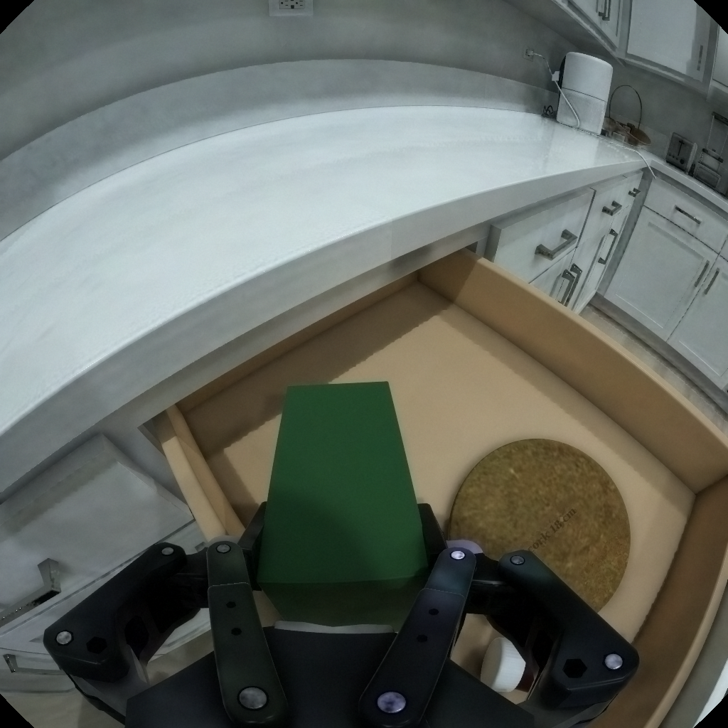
Q1. What distance separates the air purifier at (574, 99) from the camera? I need it in inches.
A1. 35.9 inches

Q2. Find the depth of the drawer at (92, 498). I need it in inches.
A2. 7.7 inches

Q3. Depth estimate for pixel (550, 175), please. I need it in inches.
A3. 13.9 inches

Q4. Which one is closer up, pixel (430, 296) or pixel (362, 468)?
A4. pixel (362, 468)

